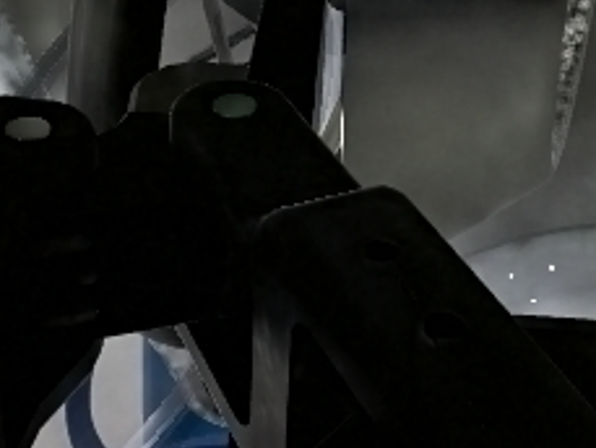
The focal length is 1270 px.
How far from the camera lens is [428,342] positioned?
8.6 cm

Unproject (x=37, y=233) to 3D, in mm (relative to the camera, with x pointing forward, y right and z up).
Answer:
(113, -23, -1)

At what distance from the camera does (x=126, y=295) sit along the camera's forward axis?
120 mm

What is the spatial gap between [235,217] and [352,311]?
20mm

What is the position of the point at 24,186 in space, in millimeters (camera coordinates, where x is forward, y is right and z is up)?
(106, -23, 3)

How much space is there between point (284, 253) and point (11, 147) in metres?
0.030

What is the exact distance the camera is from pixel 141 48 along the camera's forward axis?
0.463 ft

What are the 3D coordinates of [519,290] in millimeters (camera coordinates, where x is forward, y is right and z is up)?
(251, 44, -13)

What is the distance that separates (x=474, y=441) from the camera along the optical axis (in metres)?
0.080

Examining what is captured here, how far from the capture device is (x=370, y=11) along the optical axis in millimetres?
148

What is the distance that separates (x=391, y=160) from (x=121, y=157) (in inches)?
2.09

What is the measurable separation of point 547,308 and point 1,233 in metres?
0.165

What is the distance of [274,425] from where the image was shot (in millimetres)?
107

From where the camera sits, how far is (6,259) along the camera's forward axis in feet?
0.339

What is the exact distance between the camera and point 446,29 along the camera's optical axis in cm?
15.4

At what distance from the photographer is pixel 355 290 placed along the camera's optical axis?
91 millimetres

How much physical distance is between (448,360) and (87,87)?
0.237ft

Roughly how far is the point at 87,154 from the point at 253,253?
0.067ft
